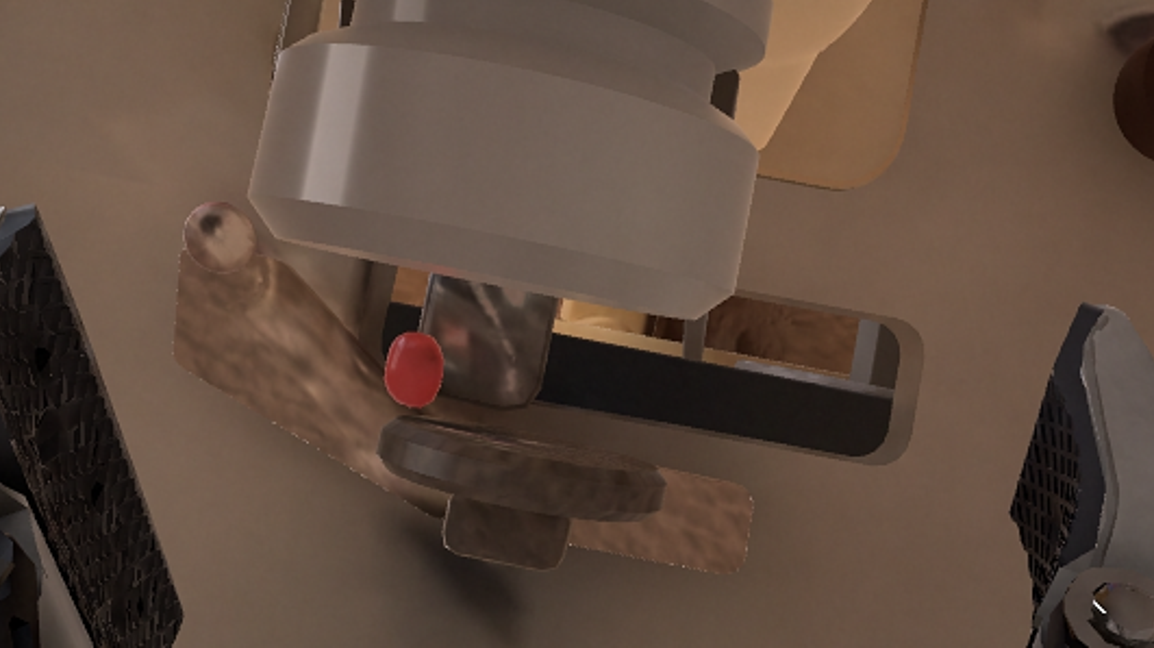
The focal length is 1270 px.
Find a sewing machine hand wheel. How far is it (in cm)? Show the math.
Location: (557, 142)
Endpoints: (293, 45), (747, 136)
Apparent size = sqrt((747 - 293)^2 + (136 - 45)^2) = 463 px
Real size: about 6.3 cm
Distance = focal length * real size / apparent size = 1270 * 6.3 / 463 = 17.3 cm
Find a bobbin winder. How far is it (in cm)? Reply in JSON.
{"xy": [233, 312], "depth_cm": 35.9}
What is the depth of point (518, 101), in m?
0.159
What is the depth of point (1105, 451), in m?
0.114
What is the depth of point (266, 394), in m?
0.357
